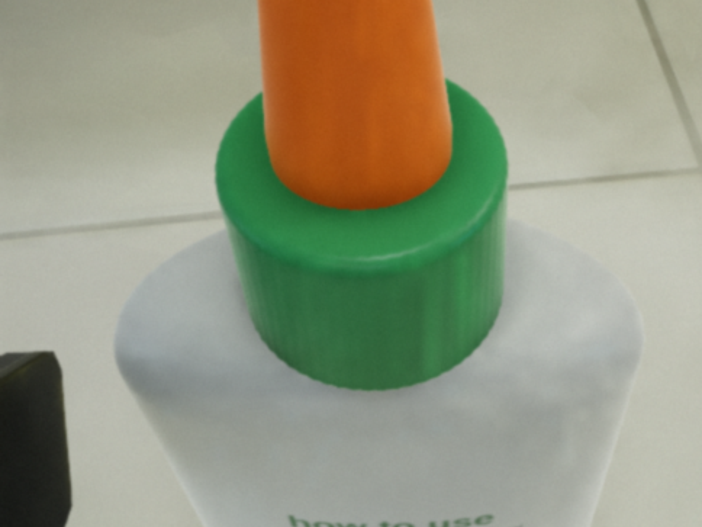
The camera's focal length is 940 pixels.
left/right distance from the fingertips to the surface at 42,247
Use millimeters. left: 97 mm
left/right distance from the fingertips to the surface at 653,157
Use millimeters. right: 53 mm
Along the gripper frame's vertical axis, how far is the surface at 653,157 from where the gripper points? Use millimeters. up: 22 mm
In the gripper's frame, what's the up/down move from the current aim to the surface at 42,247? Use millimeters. up: 3 mm
